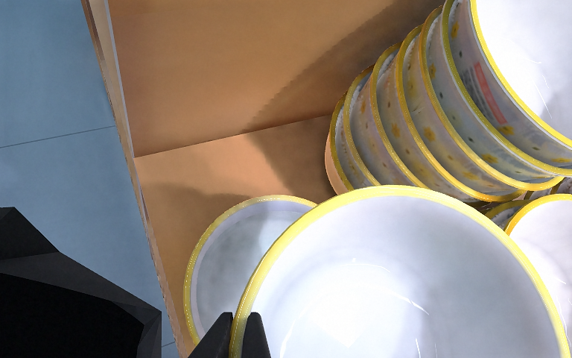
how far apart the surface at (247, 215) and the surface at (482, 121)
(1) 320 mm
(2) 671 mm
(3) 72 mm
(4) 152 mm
4
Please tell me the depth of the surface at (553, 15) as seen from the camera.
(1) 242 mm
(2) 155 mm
1
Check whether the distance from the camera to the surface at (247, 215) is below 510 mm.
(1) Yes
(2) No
1
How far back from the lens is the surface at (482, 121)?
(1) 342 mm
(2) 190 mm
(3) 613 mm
2
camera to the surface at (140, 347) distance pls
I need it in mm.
16 mm
